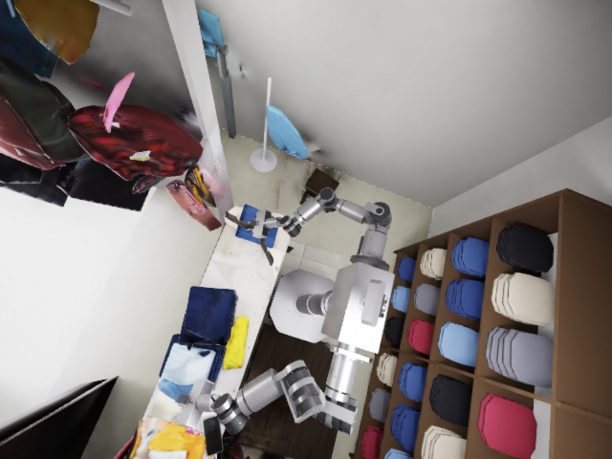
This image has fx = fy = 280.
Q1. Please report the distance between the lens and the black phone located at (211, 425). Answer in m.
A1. 1.43 m

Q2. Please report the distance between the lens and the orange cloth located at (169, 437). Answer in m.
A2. 1.38 m

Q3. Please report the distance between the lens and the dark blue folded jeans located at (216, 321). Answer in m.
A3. 1.32 m

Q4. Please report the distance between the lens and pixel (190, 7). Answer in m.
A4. 0.92 m

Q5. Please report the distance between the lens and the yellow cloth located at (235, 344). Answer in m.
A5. 1.53 m

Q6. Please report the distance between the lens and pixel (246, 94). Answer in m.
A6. 2.55 m

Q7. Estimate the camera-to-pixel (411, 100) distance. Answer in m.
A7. 2.08 m

